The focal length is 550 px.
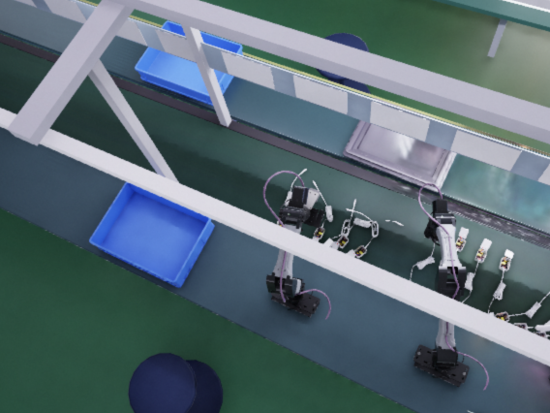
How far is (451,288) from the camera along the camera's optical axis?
1909mm

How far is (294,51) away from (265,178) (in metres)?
1.12

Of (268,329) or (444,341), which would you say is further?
(268,329)

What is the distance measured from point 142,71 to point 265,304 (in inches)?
52.35

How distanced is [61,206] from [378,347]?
1.60 m

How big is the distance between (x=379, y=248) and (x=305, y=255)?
3.573ft

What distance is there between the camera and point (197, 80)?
279.5 cm

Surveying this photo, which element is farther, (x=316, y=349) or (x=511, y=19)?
(x=511, y=19)

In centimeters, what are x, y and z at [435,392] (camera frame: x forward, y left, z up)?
(209.6, -61.1, -70.7)

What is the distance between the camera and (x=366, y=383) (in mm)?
2139

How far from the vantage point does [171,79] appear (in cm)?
281.9

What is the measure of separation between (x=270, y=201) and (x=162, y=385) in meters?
0.97

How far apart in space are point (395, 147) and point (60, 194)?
1603 mm

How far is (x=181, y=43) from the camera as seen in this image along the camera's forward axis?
2212 millimetres

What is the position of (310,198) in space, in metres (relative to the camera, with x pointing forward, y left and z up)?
(2.028, -0.130, 0.030)

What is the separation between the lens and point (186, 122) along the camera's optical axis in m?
2.73

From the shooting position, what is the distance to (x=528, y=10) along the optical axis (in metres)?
2.72

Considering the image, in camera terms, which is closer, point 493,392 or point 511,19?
point 493,392

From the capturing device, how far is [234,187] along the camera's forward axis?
254.8cm

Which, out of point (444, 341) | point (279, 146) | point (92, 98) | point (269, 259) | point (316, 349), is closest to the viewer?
point (444, 341)

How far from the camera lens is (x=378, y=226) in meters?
2.37

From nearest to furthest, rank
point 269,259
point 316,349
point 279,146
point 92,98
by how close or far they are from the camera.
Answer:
point 316,349, point 269,259, point 279,146, point 92,98

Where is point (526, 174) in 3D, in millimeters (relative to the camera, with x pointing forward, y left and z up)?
(1912, -871, 109)
